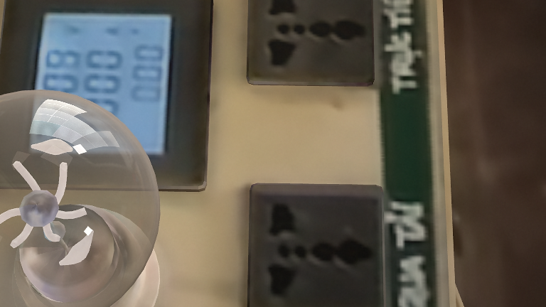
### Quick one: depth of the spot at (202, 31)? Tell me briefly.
Roughly 37 centimetres from the viewpoint.

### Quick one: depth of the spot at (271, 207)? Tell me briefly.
Roughly 35 centimetres from the viewpoint.

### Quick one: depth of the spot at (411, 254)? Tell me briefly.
Roughly 35 centimetres from the viewpoint.

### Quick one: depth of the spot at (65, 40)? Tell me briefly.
Roughly 37 centimetres from the viewpoint.

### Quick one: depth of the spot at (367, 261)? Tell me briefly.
Roughly 35 centimetres from the viewpoint.

